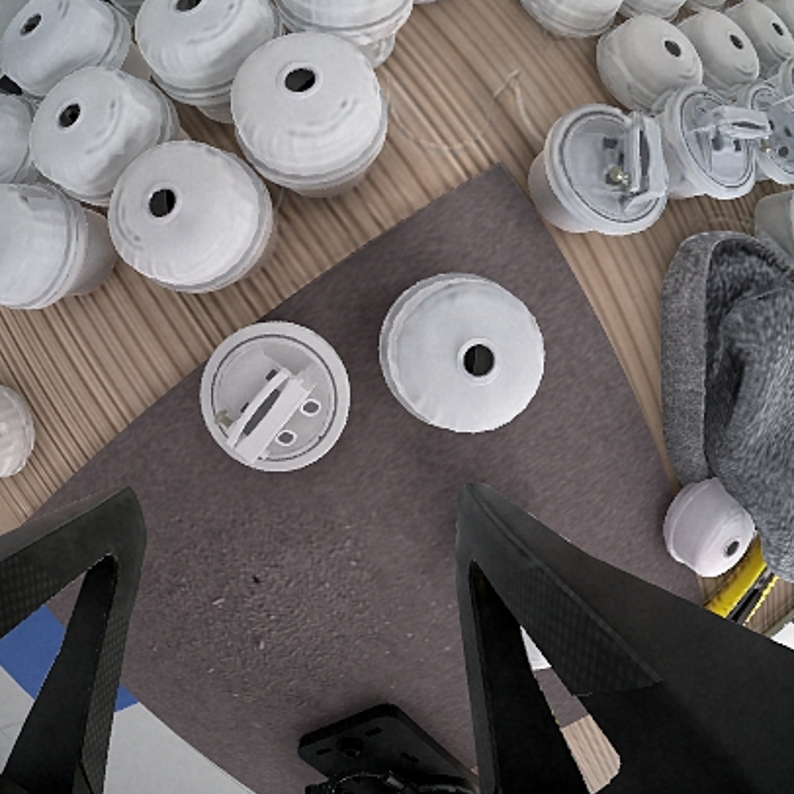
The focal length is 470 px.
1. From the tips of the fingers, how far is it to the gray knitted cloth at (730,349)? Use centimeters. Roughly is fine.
20
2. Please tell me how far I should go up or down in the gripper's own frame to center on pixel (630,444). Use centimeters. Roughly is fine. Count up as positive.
-4
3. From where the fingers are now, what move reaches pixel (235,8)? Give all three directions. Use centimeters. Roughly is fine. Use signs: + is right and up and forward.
[-2, 12, 8]
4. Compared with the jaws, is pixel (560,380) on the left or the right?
right
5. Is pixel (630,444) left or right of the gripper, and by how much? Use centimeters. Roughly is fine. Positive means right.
14
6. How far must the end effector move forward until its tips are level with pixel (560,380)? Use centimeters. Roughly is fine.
10
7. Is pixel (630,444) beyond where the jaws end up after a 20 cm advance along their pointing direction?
No
